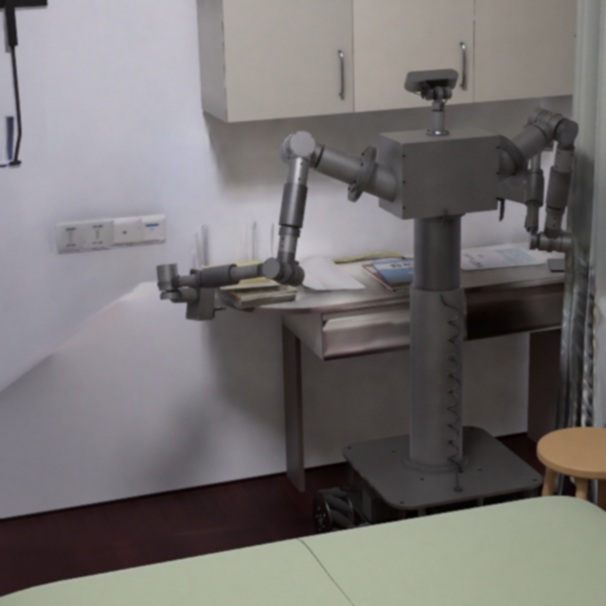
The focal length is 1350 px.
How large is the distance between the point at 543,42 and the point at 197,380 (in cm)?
157.3

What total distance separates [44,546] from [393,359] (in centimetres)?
135.6

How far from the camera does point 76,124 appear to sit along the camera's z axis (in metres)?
4.155

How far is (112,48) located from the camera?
4.130 meters

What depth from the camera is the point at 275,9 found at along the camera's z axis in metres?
3.952

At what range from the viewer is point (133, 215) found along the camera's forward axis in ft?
14.077

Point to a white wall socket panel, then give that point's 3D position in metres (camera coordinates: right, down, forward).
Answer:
[132, 225], at (-0.543, -0.245, 4.290)

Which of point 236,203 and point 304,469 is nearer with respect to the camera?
point 236,203

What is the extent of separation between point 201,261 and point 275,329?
396 millimetres

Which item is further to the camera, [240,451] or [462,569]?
[240,451]

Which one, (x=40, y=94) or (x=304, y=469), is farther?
(x=304, y=469)

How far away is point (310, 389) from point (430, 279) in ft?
3.078

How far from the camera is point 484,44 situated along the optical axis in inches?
165.26

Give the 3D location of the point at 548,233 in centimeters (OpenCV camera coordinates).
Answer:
(74.2, -21.0, 407.7)

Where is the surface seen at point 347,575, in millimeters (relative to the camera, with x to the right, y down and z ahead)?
(93, 578, 2865)

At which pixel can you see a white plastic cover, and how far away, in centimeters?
[325, 275], 437.2 centimeters

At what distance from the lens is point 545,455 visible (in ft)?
12.160

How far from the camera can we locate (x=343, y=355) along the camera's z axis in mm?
4178

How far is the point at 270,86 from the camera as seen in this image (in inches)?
157.91
